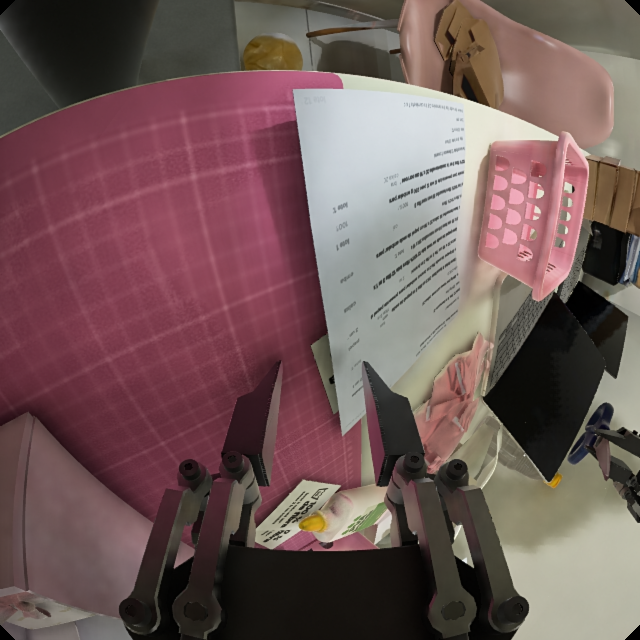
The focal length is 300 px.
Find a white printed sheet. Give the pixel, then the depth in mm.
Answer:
(397, 165), 124 mm

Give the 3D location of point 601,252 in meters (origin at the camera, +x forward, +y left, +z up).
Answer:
(0.727, -0.990, 0.237)

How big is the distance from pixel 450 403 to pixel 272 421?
225 mm

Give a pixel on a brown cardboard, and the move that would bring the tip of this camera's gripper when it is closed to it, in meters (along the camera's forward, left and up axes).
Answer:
[469, 35], offset (0.287, -0.351, 0.692)

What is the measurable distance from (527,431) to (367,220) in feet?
1.522

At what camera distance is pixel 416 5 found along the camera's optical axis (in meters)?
0.362

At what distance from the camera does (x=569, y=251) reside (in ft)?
0.810

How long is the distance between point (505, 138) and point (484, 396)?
1.166 ft

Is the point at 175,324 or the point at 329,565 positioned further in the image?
the point at 175,324

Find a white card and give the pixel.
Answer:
(305, 502)

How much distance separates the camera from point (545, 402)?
406 mm

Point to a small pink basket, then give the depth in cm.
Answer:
[514, 193], 23.1 cm

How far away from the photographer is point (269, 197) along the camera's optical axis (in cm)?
10.7

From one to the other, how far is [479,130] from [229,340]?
214 mm

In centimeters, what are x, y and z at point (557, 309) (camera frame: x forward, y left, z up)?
(47.7, -47.2, 2.1)

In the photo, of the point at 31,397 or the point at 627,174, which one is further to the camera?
the point at 627,174

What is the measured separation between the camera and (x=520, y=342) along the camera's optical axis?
0.418 m

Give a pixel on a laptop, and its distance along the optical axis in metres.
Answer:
(551, 360), 0.435 metres

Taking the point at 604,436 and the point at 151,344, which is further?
the point at 604,436

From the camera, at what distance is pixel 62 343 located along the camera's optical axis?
3.14 inches

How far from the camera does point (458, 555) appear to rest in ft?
1.146

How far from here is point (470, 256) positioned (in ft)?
0.721
